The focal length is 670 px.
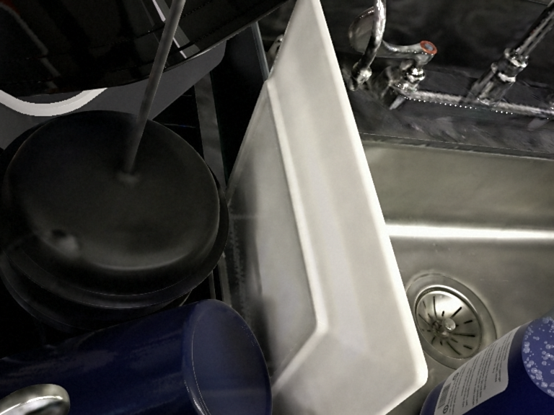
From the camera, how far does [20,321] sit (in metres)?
0.40

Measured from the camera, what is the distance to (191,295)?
17.85 inches

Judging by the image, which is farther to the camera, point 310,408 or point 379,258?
point 310,408

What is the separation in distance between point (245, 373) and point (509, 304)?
59.3cm

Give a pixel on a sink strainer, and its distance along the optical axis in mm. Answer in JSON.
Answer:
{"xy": [462, 333], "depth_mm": 754}

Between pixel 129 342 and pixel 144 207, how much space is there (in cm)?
5.7

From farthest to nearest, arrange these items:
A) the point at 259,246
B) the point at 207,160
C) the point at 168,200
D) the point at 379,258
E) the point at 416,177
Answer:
the point at 416,177, the point at 207,160, the point at 259,246, the point at 168,200, the point at 379,258

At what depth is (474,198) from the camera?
2.551ft

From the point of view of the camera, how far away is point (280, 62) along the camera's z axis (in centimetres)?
29.0

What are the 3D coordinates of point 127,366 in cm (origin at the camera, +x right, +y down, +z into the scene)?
(-5.4, 5.7, 24.0)

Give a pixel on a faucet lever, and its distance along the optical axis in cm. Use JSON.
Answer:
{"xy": [388, 50], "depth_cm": 60.9}

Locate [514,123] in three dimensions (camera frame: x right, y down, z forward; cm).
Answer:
(25.7, -9.1, 72.1)

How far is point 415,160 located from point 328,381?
0.48 m

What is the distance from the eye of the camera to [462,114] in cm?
69.3

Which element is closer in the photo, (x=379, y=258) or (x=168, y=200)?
(x=379, y=258)

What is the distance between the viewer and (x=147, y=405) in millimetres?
233

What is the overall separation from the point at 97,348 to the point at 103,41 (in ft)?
0.43

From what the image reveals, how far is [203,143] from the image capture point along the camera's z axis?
0.56 m

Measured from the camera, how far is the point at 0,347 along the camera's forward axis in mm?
389
